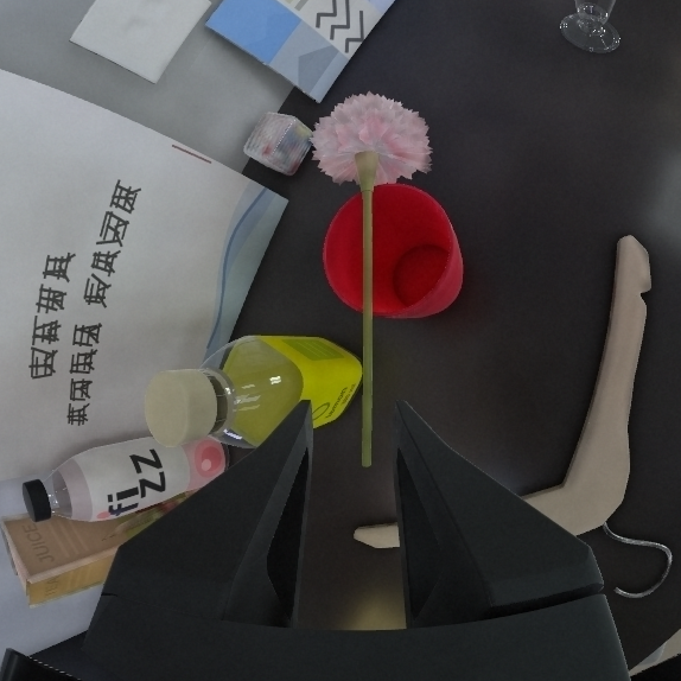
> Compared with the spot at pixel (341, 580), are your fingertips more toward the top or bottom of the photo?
The fingertips are closer to the top edge than the spot at pixel (341, 580).
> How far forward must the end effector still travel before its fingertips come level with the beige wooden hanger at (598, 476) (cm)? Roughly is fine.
Approx. 4 centimetres.
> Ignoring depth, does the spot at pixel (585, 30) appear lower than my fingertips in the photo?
No.
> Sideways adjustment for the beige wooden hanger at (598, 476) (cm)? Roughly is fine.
It's 17 centimetres right.
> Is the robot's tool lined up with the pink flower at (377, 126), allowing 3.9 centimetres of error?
No.
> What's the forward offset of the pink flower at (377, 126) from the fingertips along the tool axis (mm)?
Approx. 111 millimetres.
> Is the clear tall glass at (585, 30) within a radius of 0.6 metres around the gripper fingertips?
Yes.
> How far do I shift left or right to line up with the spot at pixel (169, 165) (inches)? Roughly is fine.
Approximately 5 inches left.
